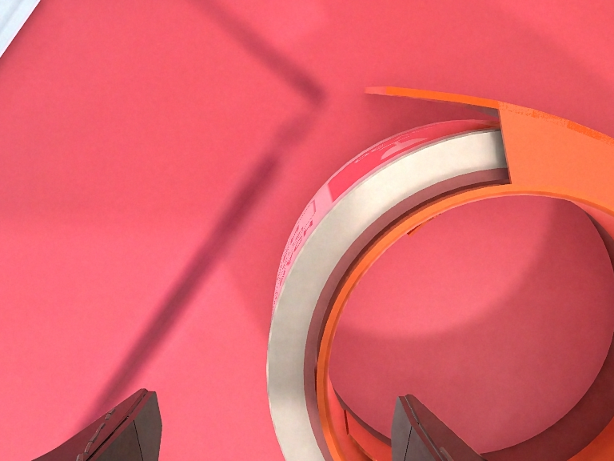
[INFO] the spot at pixel (294, 230) distance from lens (cm): 20.7
[INFO] the spot at pixel (590, 450) depth beyond the spot at pixel (524, 113) (cm): 4.1
[INFO] the spot at pixel (316, 359) distance to camera (cm): 20.6
[INFO] camera range to the spot at pixel (394, 143) (cm): 19.1
[INFO] direct distance the spot at pixel (590, 450)–the spot at pixel (316, 359) (cm): 6.6
